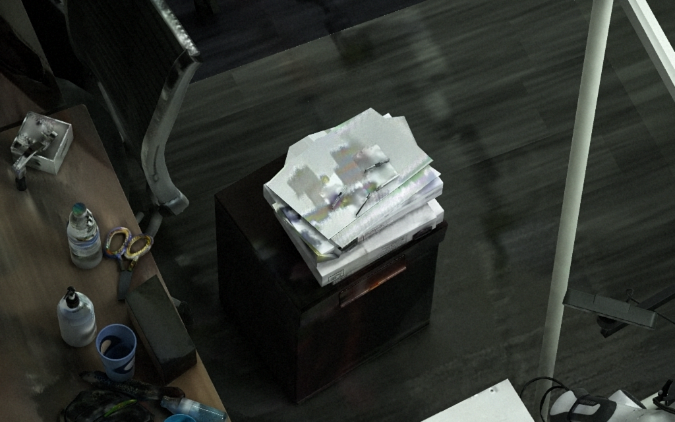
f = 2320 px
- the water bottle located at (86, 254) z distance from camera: 4.62 metres
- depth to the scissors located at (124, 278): 4.66 metres
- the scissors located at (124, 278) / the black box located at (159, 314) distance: 0.15 metres
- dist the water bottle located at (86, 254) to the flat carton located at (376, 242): 0.64 metres
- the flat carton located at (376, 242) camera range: 4.88 metres
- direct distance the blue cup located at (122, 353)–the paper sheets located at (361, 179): 0.67 metres
